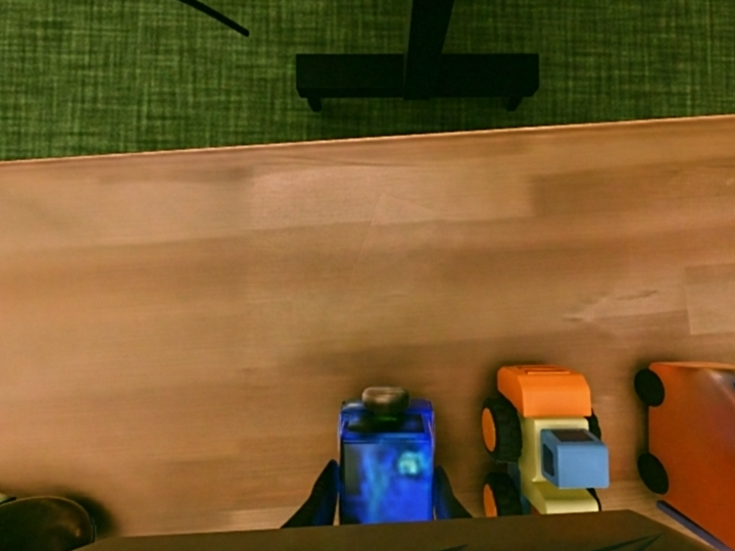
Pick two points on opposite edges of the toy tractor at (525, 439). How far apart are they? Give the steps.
Physical size ~ 6.0 cm
Edge pixels: (484, 441), (601, 437)
Size in the image = sqrt((601 - 484)**2 + (441 - 437)**2) = 117 px
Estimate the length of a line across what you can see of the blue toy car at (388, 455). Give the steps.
Physical size ~ 4.1 cm
Edge pixels: (339, 455), (433, 455)
Size in the image = 433 - 339 = 94 px
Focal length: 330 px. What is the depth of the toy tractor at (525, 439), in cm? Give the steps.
Depth = focal length * physical size / size in the image = 330 * 6.0 / 117 = 16.9 cm
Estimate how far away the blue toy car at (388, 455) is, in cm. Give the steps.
Depth = focal length * physical size / size in the image = 330 * 4.1 / 94 = 14.4 cm
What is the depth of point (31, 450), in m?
0.197
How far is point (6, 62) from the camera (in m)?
0.673
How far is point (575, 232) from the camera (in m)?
0.207
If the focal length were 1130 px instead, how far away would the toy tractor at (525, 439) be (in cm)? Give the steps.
Depth = focal length * physical size / size in the image = 1130 * 6.0 / 117 = 57.9 cm
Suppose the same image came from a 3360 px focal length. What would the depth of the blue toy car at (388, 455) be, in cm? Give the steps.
Depth = focal length * physical size / size in the image = 3360 * 4.1 / 94 = 146.6 cm
